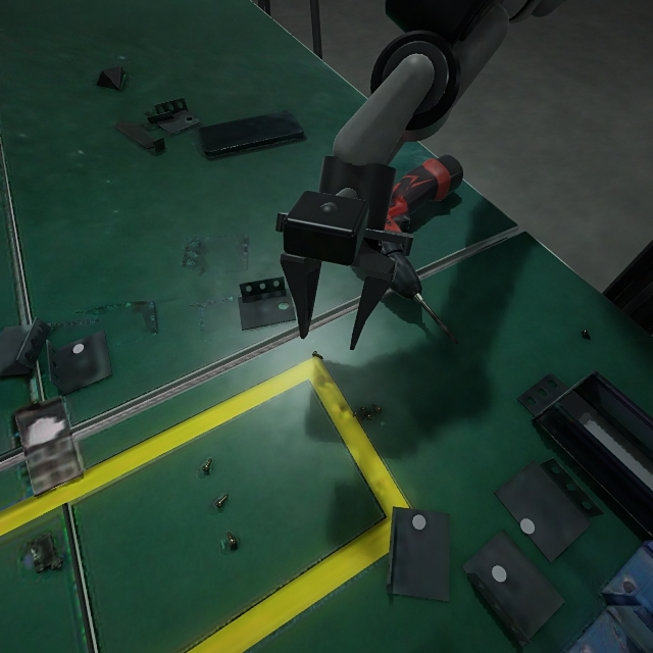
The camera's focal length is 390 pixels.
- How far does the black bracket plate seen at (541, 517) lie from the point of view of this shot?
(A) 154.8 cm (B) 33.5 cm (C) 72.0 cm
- B
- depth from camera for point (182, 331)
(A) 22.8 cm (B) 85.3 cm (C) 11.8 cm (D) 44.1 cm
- D
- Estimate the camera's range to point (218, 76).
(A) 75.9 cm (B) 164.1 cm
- A
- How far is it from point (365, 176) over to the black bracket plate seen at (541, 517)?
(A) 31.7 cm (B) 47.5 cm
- A
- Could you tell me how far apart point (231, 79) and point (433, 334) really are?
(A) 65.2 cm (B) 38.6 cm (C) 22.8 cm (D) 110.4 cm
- A
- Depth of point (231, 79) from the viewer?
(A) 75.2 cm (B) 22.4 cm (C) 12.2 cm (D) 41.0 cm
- A
